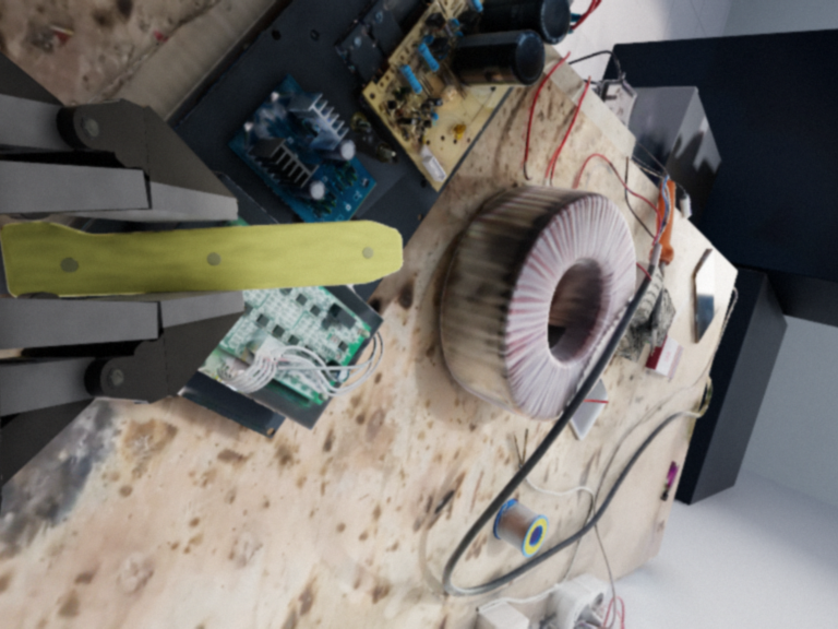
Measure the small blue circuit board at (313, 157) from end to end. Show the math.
Physical size: about 8.0 cm
Edges: (259, 104), (361, 204)
Size in pixels = sqrt((361 - 259)^2 + (204 - 104)^2) = 143 px
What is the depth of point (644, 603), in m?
0.894
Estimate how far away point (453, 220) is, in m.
0.433
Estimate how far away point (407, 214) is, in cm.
36.6
